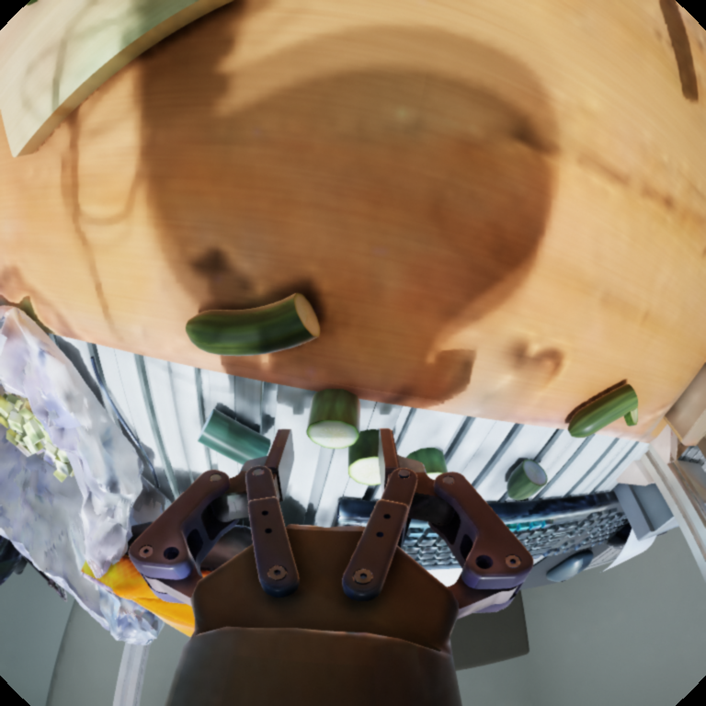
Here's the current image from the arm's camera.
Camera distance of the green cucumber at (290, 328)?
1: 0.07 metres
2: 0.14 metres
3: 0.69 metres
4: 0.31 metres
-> 2
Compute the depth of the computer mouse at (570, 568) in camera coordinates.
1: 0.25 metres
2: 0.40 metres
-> 2
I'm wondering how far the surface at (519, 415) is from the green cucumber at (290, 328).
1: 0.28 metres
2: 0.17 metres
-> 2
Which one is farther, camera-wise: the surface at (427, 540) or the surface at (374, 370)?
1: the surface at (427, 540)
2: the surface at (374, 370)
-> 1
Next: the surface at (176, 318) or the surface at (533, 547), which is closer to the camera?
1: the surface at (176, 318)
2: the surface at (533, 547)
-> 1
